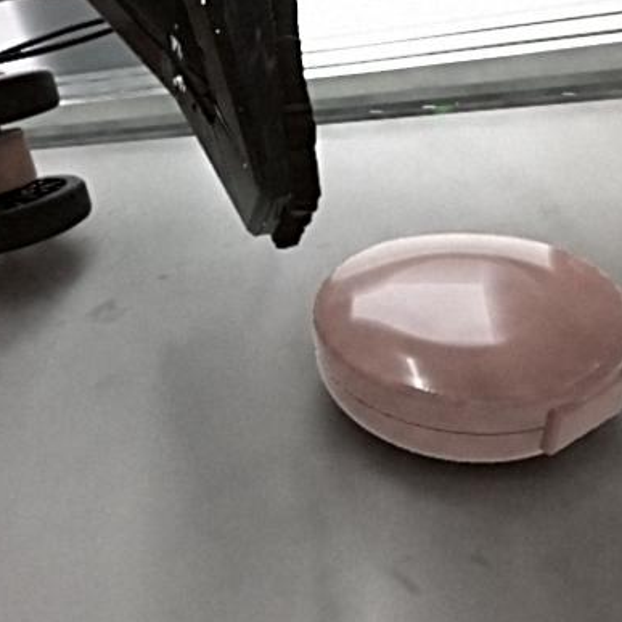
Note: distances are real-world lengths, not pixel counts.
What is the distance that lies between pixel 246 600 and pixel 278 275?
3.79 inches

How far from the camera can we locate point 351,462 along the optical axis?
11.5 centimetres

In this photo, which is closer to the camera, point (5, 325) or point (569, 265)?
point (569, 265)

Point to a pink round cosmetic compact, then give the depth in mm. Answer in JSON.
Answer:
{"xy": [532, 312], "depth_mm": 115}

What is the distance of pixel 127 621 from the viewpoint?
0.09 m

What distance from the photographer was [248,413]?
0.13m

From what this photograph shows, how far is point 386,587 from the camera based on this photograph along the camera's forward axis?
0.310 ft

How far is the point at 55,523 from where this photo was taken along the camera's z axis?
10.5 centimetres

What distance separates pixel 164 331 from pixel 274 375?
3.6cm

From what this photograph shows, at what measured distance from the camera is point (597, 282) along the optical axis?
122 mm

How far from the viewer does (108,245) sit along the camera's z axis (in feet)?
0.64

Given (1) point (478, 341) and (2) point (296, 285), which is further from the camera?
(2) point (296, 285)

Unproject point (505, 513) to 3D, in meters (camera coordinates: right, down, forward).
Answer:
(0.032, 0.034, 0.105)

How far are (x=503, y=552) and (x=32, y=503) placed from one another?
87 millimetres

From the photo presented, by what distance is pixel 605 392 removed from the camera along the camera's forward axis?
0.10 metres

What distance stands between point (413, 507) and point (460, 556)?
0.43 inches

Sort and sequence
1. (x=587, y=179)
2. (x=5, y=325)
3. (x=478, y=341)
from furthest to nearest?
(x=587, y=179), (x=5, y=325), (x=478, y=341)

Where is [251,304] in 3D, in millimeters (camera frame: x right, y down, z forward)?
(-18, -2, 160)
